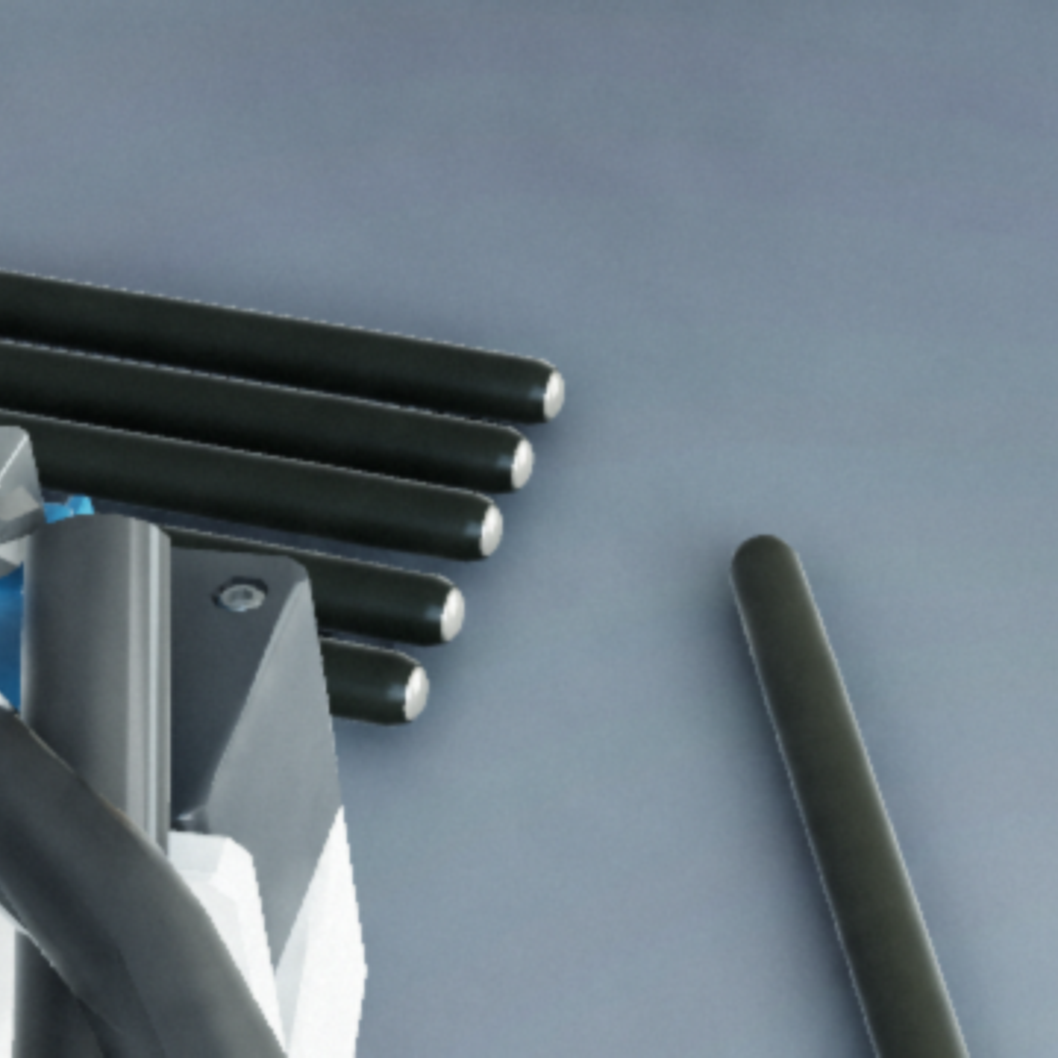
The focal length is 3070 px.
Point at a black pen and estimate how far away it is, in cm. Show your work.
Position in the image: (774, 574)
Opposite edges: (802, 816), (878, 791)
Apparent span = √((878 − 802)² + (816 − 791)²) = 80 px
Actual span ≈ 1.0 cm
Distance from the camera = focal length × actual span / apparent span = 3070 × 1.0 / 80 = 38.4 cm
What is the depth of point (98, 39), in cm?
53.6
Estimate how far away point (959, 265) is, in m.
0.492
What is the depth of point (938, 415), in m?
0.465
